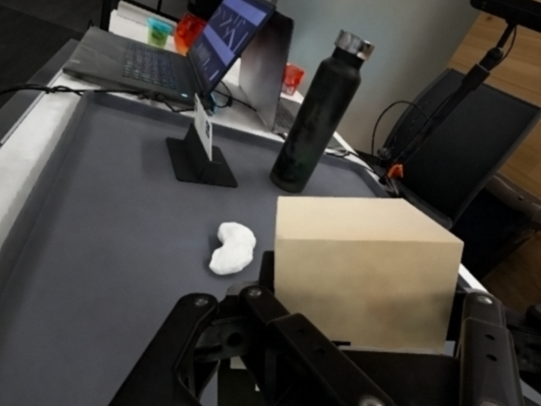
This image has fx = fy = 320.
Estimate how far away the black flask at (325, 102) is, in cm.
51.4
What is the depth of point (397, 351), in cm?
9.3
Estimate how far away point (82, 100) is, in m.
0.508
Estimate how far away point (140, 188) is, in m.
0.417
